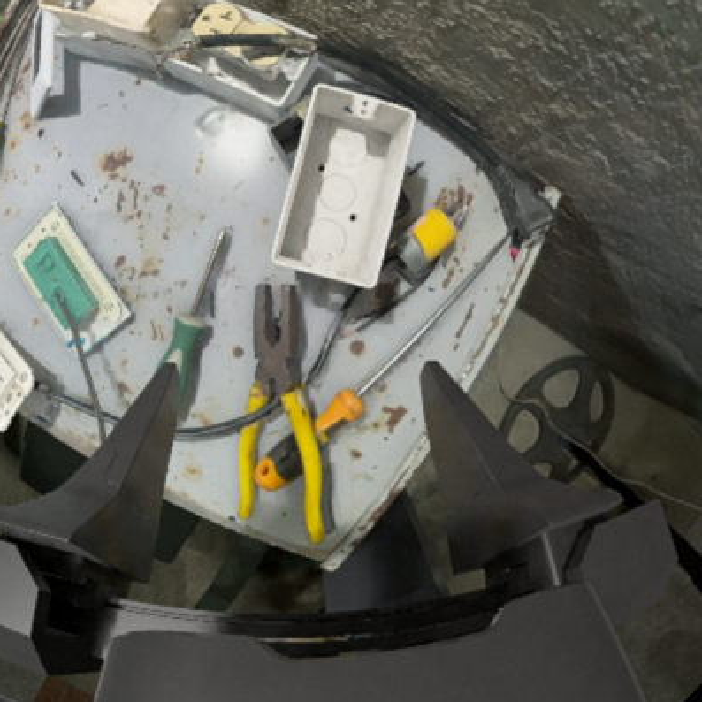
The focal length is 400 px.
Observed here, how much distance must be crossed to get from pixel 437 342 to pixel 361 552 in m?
0.350

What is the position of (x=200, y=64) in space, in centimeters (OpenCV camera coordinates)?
(-10.9, -22.2, 23.3)

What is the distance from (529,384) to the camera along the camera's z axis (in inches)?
42.80

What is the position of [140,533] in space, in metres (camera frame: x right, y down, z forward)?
(-0.058, 0.056, 0.096)

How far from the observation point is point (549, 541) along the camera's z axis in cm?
8.3

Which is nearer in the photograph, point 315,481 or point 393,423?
point 315,481

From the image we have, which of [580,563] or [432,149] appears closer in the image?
[580,563]

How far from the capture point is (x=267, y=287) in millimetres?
285

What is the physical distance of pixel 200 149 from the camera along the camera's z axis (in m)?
0.259

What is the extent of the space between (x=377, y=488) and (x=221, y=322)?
0.206m

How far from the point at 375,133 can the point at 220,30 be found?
128 mm

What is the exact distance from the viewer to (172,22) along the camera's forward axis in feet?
0.570

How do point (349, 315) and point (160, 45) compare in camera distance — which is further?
point (349, 315)

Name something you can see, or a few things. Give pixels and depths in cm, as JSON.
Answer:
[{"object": "outlet", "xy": [80, 297], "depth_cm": 25.2}, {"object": "yellow handled pliers", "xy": [273, 363], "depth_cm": 28.8}, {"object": "black cord", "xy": [527, 206], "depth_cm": 25.9}, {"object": "white wall box", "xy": [329, 198], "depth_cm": 24.1}]

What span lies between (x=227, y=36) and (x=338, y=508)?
38.6 cm

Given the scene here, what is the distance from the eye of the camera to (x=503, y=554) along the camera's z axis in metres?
0.099

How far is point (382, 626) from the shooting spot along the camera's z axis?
0.081 metres

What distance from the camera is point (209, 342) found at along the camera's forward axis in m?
0.301
